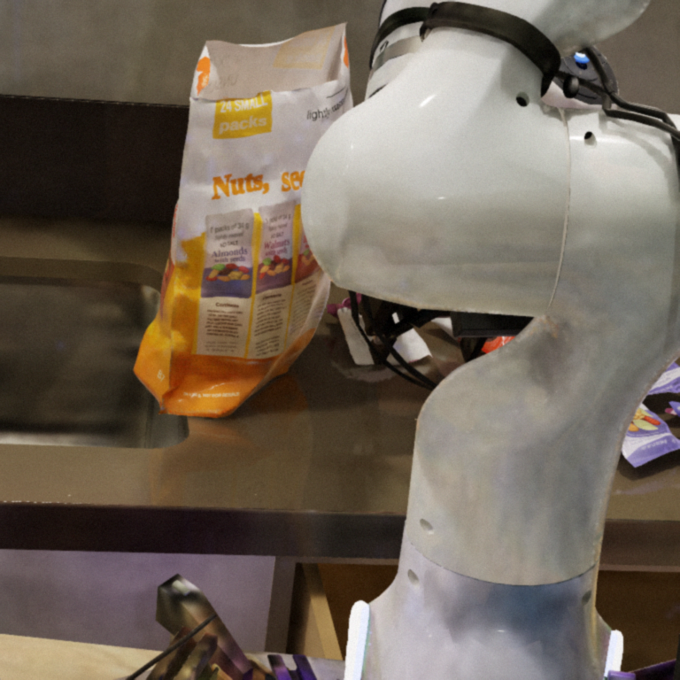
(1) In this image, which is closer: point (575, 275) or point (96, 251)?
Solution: Point (575, 275)
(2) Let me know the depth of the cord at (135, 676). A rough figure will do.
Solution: 1.1 m
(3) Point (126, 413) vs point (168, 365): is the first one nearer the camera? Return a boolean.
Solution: False
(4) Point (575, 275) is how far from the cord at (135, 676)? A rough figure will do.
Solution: 0.3 m
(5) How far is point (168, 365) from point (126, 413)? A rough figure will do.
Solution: 0.4 m
